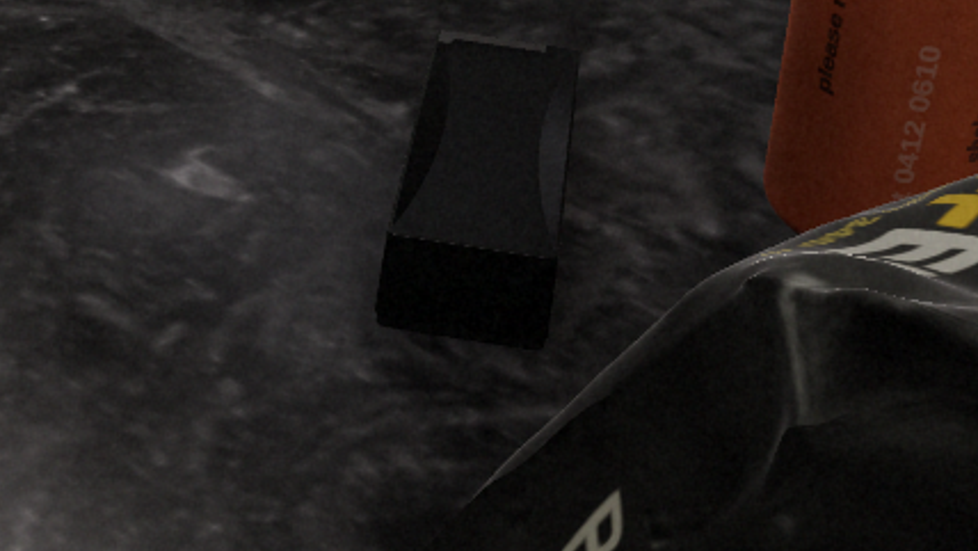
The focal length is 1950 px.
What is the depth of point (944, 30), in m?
0.461
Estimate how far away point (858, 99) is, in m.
0.479
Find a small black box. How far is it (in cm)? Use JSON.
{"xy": [474, 110], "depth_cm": 54.1}
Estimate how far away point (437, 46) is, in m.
0.571
